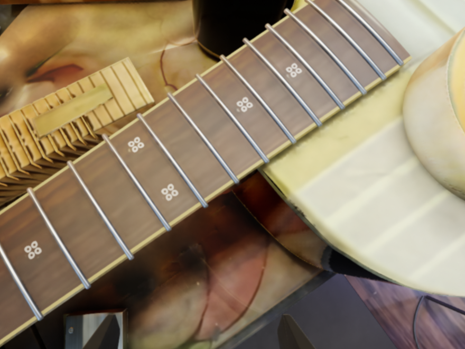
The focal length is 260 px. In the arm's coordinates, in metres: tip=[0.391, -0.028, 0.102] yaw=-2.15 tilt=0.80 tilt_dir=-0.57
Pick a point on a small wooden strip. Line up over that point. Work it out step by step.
Small wooden strip: pixel (86, 101)
Where the gripper would land: (199, 284)
Error right in the picture ≈ -0.089 m
Error up in the picture ≈ 0.143 m
Picture right, in the arm's axes = (cos(yaw), sin(yaw)) = (cos(-2.15), sin(-2.15)) = (-0.547, -0.837)
Picture up, in the arm's axes = (-sin(yaw), cos(yaw)) = (0.837, -0.547)
Move = error right × picture right + error up × picture up = -0.089 × (-0.547, -0.837) + 0.143 × (0.837, -0.547) = (0.168, -0.004) m
Target = tip + move = (0.391, -0.028) + (0.168, -0.004) = (0.559, -0.032) m
Distance to move = √(0.168² + (-0.004)²) = 0.168 m
Lined up before the move (within 0.02 m)? 0.168 ≥ 0.02, so no
